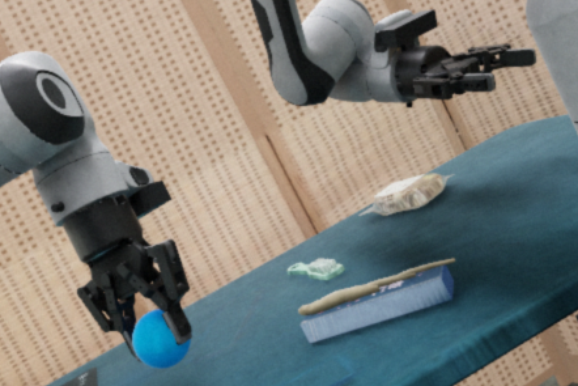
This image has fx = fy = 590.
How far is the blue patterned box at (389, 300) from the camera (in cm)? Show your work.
True span ≈ 16.6 cm
Edges: (301, 328), (453, 281)
Span in pixels = √((453 − 301)² + (328 − 281)²) = 159 px
Depth = focal length × true span / span in pixels = 590 × 16.6 / 159 = 61.6 cm
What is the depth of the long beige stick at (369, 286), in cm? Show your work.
True span ≈ 17.6 cm
Edges: (298, 312), (453, 257)
Span in pixels = √((453 − 298)² + (312 − 257)²) = 164 px
Depth = focal length × true span / span in pixels = 590 × 17.6 / 164 = 63.3 cm
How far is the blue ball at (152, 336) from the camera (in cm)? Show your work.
True span ≈ 6.0 cm
Edges: (138, 321), (177, 362)
Span in pixels = √((177 − 138)² + (362 − 321)²) = 57 px
Depth = focal length × true span / span in pixels = 590 × 6.0 / 57 = 62.1 cm
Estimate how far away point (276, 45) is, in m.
0.822
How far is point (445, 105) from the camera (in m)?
1.501
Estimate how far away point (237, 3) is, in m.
1.387
